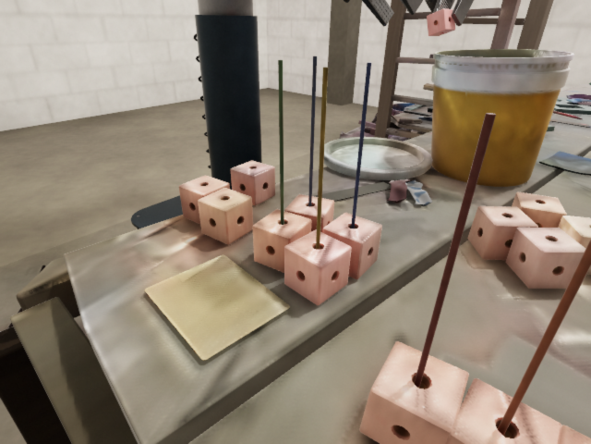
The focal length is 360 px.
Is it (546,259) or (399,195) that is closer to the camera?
(546,259)

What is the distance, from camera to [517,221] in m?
0.25

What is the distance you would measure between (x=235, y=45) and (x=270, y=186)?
67.8 cm

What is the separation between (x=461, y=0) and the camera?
21.72 inches

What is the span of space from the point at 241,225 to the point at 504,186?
10.99 inches

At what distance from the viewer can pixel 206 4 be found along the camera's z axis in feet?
2.78

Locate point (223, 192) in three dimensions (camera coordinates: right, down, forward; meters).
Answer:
(-0.057, -0.023, 0.283)

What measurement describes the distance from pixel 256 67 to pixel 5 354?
0.86m

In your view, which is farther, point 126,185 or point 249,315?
point 126,185

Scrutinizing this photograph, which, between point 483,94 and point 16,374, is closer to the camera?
point 16,374

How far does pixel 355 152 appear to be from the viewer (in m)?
0.46

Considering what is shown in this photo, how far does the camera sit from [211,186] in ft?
0.96

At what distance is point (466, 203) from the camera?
10.2cm

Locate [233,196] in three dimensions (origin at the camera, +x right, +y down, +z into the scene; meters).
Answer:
(-0.048, -0.019, 0.277)

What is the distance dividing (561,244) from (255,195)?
0.23 metres

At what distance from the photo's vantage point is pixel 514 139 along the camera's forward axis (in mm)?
350

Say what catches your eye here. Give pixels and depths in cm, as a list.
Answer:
- stick (543, 349): 10.5 cm
- pink block (442, 18): 54.7 cm

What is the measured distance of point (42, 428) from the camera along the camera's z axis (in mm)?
287
